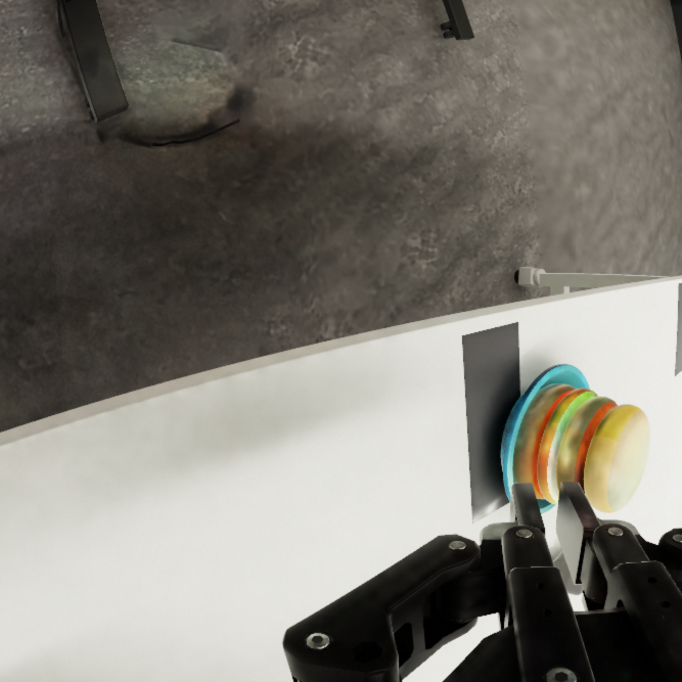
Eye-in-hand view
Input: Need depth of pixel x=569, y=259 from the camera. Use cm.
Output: Depth: 165.0 cm.
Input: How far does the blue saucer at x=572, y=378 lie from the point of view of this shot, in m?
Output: 0.256 m or so.
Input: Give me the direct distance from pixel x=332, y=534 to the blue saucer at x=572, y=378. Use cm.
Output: Just about 17.2 cm.
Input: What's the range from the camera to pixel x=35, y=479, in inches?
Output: It's about 4.8 in away.
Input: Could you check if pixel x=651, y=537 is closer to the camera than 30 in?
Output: Yes
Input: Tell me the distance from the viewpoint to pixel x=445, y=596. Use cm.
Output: 10.5 cm or so.
